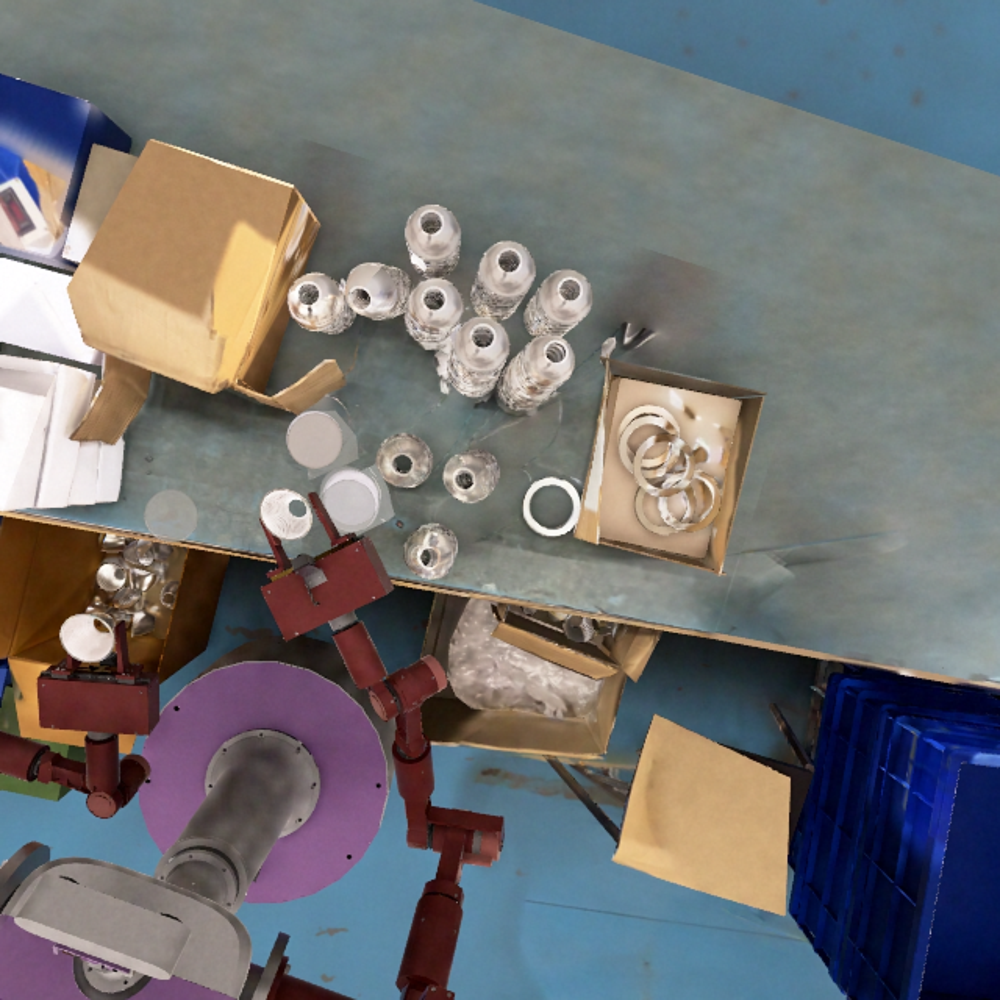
How far back from the lens is the white tapered cup near (89, 639)?
1: 1064.9cm
2: 513.2cm
3: 119.2cm
4: 247.3cm
3
How wide is the cardboard sheet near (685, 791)?
1: 121.9cm
2: 230.8cm
3: 34.0cm
4: 64.4cm
3
Work out how far the brown box near (200, 242) is from the camera's viewpoint.
1: 64.5cm
2: 106.8cm
2
